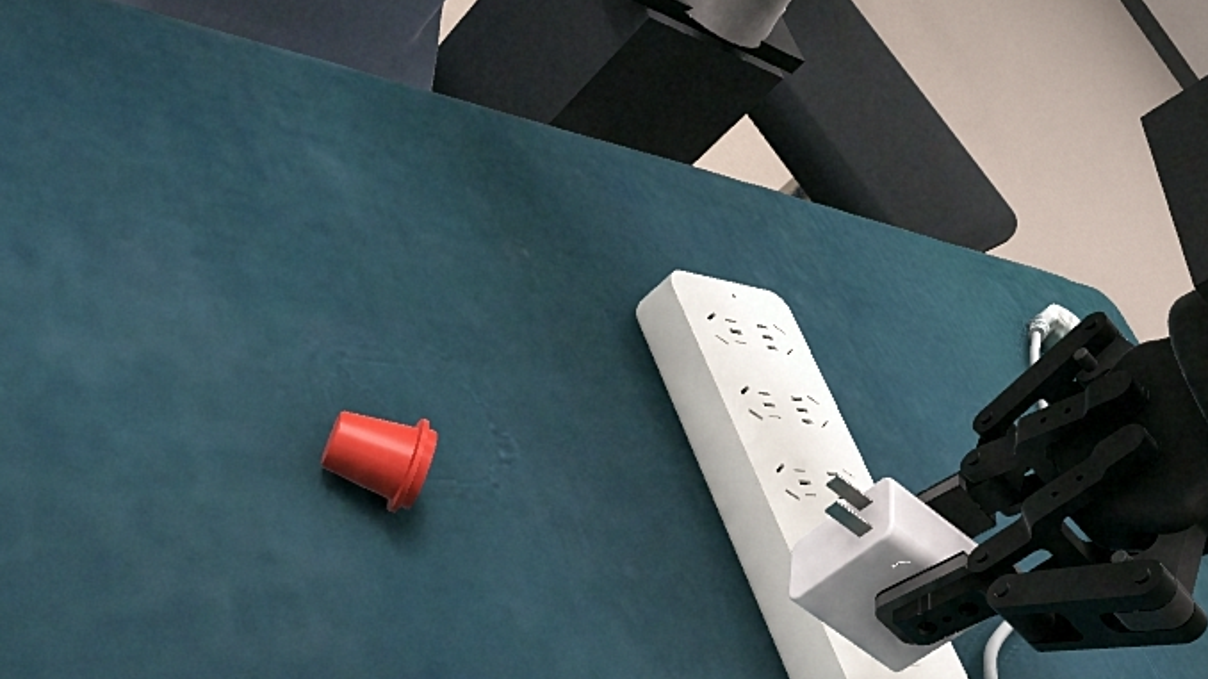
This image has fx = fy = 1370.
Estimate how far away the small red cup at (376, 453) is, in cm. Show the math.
True size: about 3.5 cm
Edges: (329, 436), (427, 472)
Size in the image = sqrt((427 - 329)^2 + (472 - 436)^2) = 104 px
Distance = focal length * true size / size in the image = 1370 * 3.5 / 104 = 46.1 cm
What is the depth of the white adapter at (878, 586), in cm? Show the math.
True size: about 5.3 cm
Edges: (844, 636), (932, 509)
Size in the image = sqrt((932 - 844)^2 + (636 - 509)^2) = 155 px
Distance = focal length * true size / size in the image = 1370 * 5.3 / 155 = 46.8 cm
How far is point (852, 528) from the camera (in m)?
0.450
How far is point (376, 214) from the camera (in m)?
0.572
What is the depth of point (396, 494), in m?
0.466
